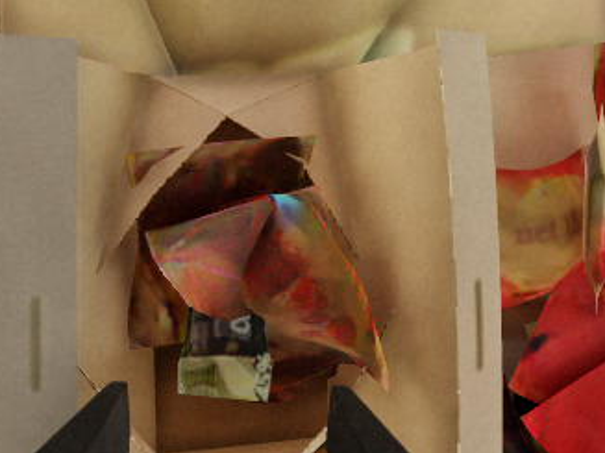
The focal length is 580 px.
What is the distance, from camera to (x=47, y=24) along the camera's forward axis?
139mm

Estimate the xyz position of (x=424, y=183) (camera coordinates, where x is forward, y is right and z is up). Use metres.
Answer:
(0.153, 0.031, 0.012)

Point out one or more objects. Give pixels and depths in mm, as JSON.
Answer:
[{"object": "dark chocolate bar", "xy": [237, 355], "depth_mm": 172}]

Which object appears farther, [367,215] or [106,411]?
[367,215]

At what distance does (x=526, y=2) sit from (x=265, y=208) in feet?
0.334

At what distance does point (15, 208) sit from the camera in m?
0.113

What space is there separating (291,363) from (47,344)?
0.285 ft

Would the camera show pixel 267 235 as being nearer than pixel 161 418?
Yes

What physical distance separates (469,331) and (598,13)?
4.06 inches

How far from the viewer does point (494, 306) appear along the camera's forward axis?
0.449 ft

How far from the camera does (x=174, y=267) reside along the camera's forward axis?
0.156 m

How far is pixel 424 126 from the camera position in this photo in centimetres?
15.0

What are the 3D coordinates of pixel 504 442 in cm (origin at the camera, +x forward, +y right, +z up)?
(20.8, 6.5, -7.0)

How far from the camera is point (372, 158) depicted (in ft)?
0.566

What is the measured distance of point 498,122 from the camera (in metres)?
0.224

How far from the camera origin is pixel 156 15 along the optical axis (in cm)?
17.3

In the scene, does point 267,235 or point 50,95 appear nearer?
point 50,95

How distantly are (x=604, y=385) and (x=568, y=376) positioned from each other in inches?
0.45
